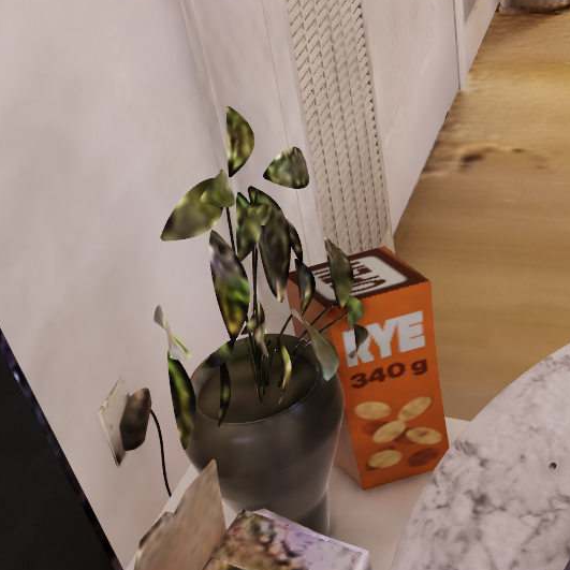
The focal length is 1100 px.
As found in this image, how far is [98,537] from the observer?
991mm

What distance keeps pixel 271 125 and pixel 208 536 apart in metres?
0.788

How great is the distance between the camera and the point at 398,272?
117.3 centimetres

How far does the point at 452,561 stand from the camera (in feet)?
3.473

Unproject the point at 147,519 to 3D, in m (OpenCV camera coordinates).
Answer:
(-0.206, 0.351, 1.645)

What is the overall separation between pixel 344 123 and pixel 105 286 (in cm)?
58.9

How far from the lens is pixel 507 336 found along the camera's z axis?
2.414 metres

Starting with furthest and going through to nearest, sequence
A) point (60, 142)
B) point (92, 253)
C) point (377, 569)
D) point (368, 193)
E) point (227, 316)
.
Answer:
point (368, 193) → point (92, 253) → point (60, 142) → point (377, 569) → point (227, 316)

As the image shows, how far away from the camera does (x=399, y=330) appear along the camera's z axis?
3.882 feet

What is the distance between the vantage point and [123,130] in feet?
4.863

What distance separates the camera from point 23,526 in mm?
893

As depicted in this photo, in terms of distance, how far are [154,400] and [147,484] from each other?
126mm

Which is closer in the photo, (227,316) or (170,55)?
(227,316)

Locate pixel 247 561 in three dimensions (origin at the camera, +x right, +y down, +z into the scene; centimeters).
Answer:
(-3.8, 27.8, 110.0)

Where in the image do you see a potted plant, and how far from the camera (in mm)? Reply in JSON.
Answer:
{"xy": [275, 413], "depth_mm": 1121}

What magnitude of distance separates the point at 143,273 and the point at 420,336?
51.5 centimetres

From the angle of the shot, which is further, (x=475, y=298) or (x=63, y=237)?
(x=475, y=298)

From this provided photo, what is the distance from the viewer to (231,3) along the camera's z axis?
1.586m
